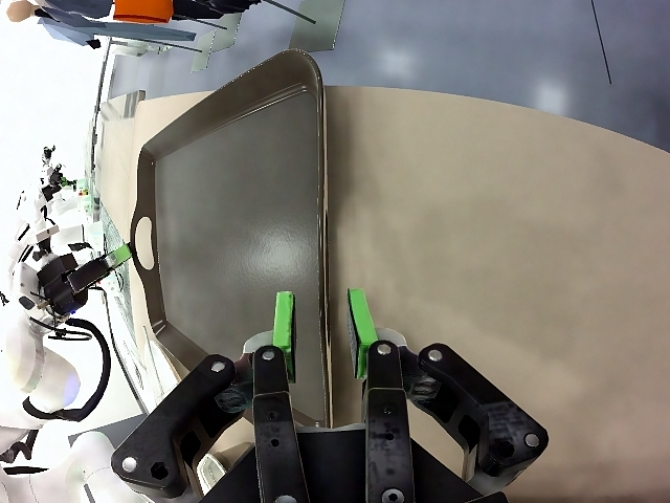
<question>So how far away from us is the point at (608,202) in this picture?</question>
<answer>9.6cm</answer>
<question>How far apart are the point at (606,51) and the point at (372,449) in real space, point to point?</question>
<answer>116.9cm</answer>
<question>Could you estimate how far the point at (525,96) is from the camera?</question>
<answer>79.7cm</answer>
